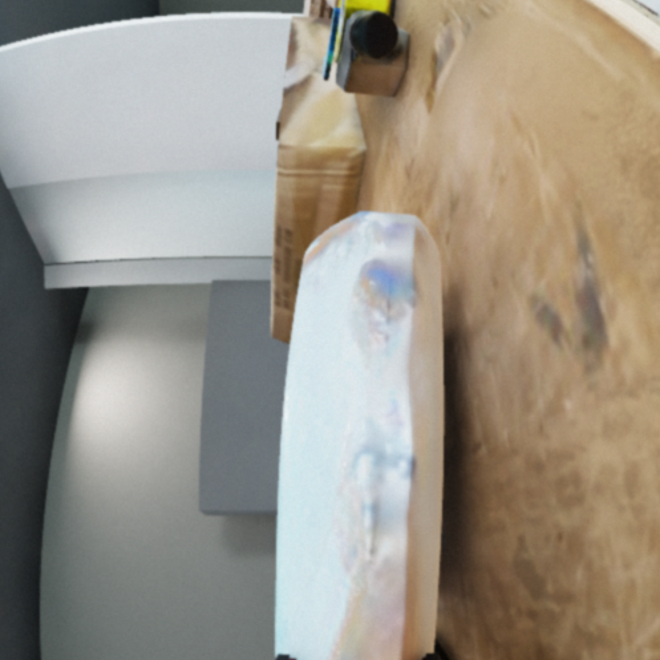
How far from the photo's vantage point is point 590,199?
144mm

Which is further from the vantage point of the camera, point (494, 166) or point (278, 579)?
point (494, 166)

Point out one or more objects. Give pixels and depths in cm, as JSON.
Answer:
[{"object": "white bubble wrapped package", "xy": [335, 517], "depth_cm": 14.4}]

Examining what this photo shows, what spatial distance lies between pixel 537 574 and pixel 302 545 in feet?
0.355

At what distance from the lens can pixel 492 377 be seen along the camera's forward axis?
225 millimetres

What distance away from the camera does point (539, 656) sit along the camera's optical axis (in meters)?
0.146

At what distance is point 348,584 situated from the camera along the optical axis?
5.23 inches

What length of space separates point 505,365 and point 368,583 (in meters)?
0.132

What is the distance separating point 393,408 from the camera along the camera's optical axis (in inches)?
6.17

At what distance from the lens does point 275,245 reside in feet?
2.287

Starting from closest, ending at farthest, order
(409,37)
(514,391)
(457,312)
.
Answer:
(514,391), (457,312), (409,37)

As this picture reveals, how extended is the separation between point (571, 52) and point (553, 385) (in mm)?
145

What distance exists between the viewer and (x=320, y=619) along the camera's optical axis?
0.134 m

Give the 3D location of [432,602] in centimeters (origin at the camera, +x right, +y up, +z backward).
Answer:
(4.1, -11.1, -15.3)

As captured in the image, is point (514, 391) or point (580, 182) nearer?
point (580, 182)

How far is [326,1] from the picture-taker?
992 millimetres

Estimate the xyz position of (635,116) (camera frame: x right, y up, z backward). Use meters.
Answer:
(0.102, 0.076, -0.114)

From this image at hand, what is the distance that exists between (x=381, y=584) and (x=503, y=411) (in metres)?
0.120
